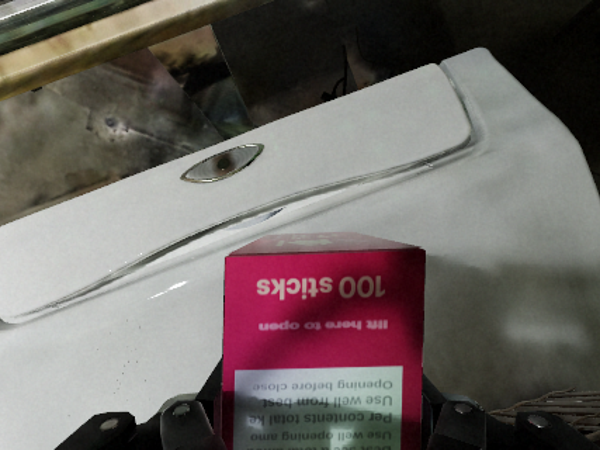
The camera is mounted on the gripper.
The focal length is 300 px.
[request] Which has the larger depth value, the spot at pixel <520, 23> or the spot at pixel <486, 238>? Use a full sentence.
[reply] Of the spot at pixel <520, 23> and the spot at pixel <486, 238>, the more remote from the camera is the spot at pixel <520, 23>.
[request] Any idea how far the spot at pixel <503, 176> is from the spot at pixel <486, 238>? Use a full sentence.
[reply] The distance from the spot at pixel <503, 176> to the spot at pixel <486, 238> is 2.4 inches.
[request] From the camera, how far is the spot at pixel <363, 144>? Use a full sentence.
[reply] The range from the camera to the spot at pixel <363, 144> is 12.6 inches.
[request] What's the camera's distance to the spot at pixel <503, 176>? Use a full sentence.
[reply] The spot at pixel <503, 176> lies at roughly 11.3 inches from the camera.
